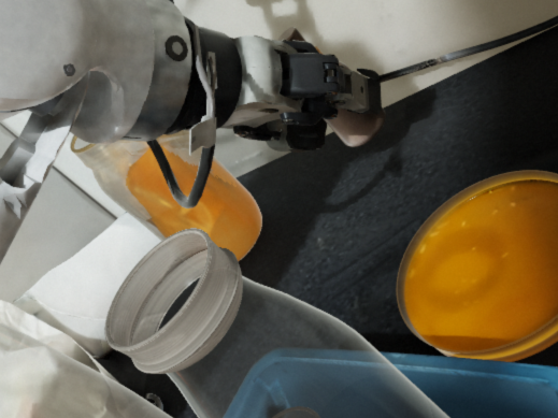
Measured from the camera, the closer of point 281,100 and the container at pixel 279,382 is the container at pixel 279,382.
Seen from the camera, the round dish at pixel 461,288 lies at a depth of 36.0 cm.
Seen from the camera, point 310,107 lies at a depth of 40.2 cm.
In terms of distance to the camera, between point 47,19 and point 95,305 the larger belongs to point 95,305.
